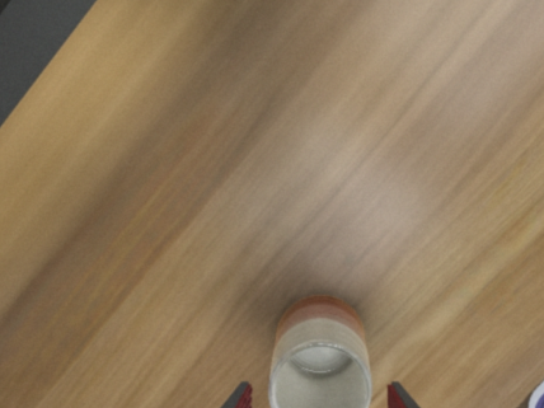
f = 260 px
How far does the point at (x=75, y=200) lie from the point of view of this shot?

It's 0.295 m away.

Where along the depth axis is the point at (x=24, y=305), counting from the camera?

It's 0.307 m away.

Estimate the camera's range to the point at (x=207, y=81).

Looks like 0.269 m.

